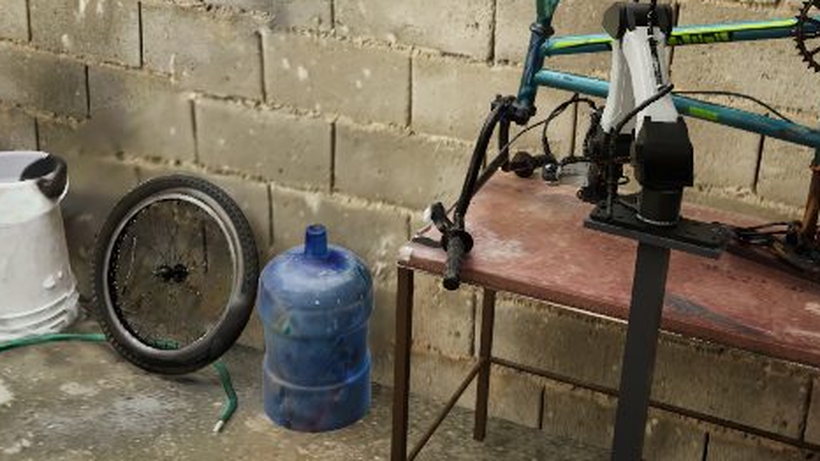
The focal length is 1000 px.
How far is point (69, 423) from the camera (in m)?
2.494
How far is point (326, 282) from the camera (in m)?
2.405
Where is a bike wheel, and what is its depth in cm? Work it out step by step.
Pixel: (159, 190)
Opposite edges: (174, 174), (174, 374)
Size in pixels = 374 - 174 = 200 px
Actual size ≈ 53.7 cm
Distance from the camera = focal length · actual size / size in pixels = 1000 · 53.7 / 200 = 268.5 cm
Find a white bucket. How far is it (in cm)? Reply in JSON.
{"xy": [27, 270], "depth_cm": 278.0}
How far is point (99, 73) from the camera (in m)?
2.828
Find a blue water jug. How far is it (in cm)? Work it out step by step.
Pixel: (303, 354)
Opposite edges: (315, 223), (315, 432)
Size in pixels = 432 - 223 = 209 px
Actual size ≈ 52.8 cm
Distance from the camera = focal length · actual size / size in pixels = 1000 · 52.8 / 209 = 252.6 cm
